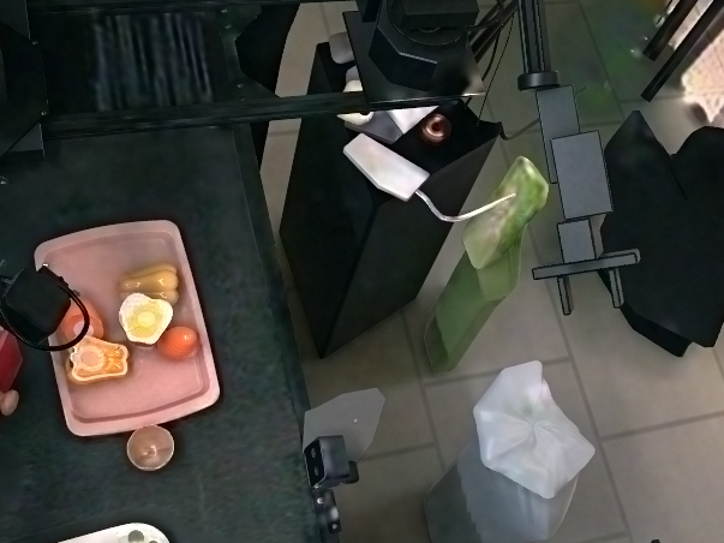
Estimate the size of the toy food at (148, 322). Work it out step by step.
True size ≈ 5.0 cm
Opposite edges: (119, 314), (168, 328)
Size in pixels = √((168 - 119)² + (328 - 314)²) = 51 px
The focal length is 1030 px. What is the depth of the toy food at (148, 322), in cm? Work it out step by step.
Distance from the camera = focal length · true size / size in pixels = 1030 · 5.0 / 51 = 101.0 cm
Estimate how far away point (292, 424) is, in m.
1.058
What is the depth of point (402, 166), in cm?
140.9
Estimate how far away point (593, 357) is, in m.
2.048
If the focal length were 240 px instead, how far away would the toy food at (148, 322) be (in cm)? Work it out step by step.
Distance from the camera = focal length · true size / size in pixels = 240 · 5.0 / 51 = 23.5 cm
